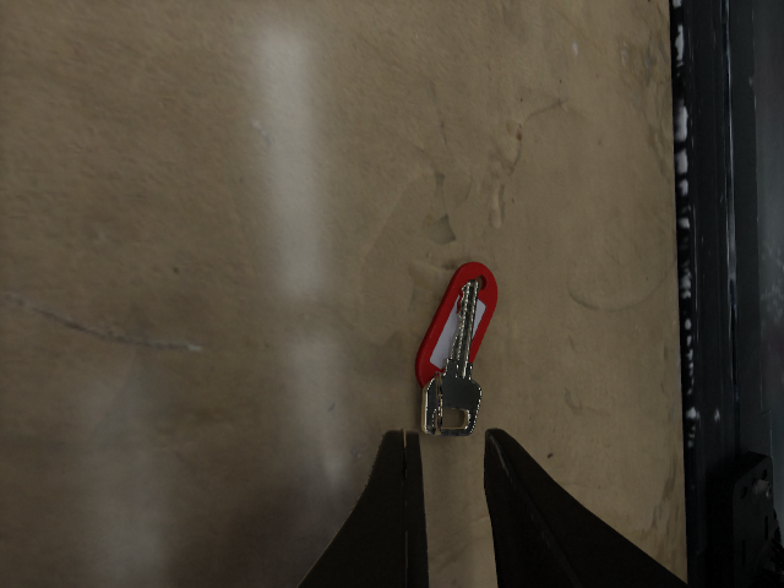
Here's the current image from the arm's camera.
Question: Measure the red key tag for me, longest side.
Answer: Estimated 0.057 m.

